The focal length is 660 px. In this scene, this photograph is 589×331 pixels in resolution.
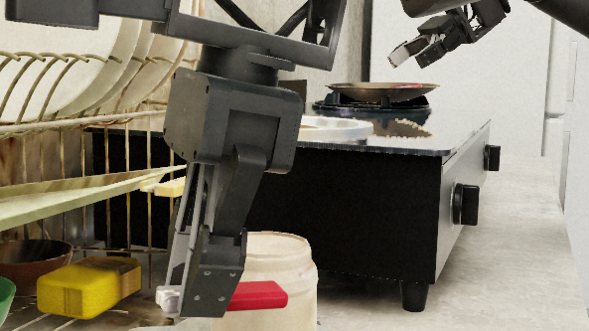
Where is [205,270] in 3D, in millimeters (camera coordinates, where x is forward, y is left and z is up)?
(356, 48, -56)

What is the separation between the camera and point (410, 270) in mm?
641

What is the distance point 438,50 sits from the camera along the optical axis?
1.167 m

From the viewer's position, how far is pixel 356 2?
2.061 m

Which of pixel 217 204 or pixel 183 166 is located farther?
pixel 183 166

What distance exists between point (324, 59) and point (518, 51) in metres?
1.759

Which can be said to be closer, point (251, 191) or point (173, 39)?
point (251, 191)

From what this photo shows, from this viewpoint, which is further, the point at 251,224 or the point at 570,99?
the point at 570,99

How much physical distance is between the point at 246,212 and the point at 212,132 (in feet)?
0.160

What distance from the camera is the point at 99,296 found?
602mm

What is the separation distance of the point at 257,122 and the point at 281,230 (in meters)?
0.347

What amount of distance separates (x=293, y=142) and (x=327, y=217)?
31.7cm

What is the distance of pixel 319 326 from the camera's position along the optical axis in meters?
0.600

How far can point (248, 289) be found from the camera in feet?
1.326

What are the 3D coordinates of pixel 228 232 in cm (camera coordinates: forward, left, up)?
(35.9, 3.5, -3.6)

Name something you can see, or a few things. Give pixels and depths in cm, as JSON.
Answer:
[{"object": "drip tray", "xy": [33, 199], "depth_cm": 61.8}, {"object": "silver burner ring", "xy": [336, 124], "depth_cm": 86.2}, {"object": "wire dish rack", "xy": [45, 125], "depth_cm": 43.5}, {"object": "yellow sponge", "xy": [101, 283], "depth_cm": 60.4}]

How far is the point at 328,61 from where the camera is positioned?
1.223 feet

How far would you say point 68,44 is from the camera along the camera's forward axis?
53.8cm
